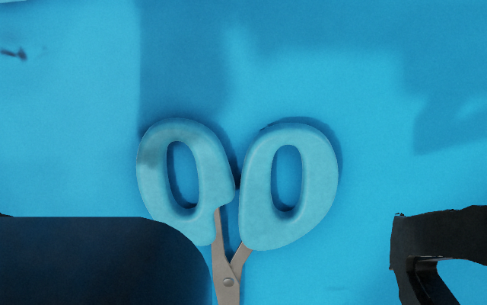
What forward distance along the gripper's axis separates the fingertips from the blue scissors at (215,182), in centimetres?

Approximately 3.2 cm.

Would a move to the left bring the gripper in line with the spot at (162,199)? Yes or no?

Yes.

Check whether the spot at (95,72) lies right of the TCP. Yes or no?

No.

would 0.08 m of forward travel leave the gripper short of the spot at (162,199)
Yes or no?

No.

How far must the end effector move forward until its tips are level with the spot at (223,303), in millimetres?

Approximately 54 mm.

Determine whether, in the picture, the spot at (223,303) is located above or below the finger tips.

Below.

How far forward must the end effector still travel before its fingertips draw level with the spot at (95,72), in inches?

Approximately 1.1 in.

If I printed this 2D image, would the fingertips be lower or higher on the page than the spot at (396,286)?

Higher.

